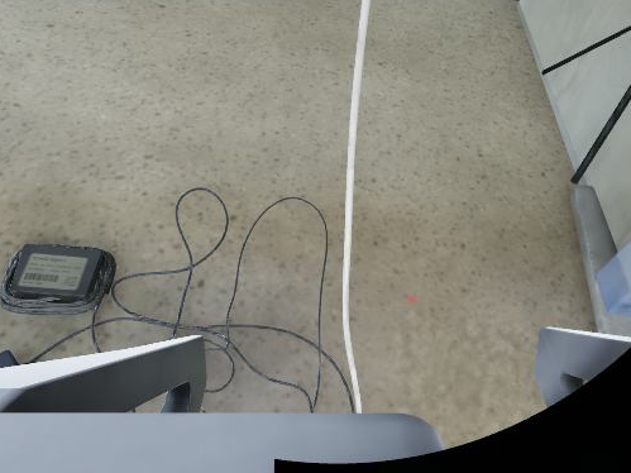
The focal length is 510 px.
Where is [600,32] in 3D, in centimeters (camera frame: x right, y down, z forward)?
(60.8, -43.6, 107.0)

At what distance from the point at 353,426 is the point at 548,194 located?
3.588ft

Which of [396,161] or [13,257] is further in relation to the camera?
[396,161]

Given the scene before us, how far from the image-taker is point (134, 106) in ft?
3.365

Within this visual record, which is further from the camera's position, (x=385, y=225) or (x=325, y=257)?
(x=385, y=225)

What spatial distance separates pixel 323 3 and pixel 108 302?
1002 millimetres

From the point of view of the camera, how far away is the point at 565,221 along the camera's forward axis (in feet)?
3.253

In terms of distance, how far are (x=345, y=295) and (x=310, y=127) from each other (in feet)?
1.949

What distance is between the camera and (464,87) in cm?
122.6

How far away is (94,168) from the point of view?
91.4cm

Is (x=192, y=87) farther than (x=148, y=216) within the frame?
Yes

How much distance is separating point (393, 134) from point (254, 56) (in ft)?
1.241

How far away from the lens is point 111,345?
0.722 m

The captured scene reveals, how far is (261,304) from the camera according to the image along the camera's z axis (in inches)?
31.17

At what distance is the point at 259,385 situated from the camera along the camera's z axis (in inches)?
28.08

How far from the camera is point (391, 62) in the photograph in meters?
1.248

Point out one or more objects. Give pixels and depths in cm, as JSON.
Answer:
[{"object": "power adapter", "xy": [34, 278], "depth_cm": 73.6}]

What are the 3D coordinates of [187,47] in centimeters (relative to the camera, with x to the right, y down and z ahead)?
(-28.7, -42.6, 117.0)
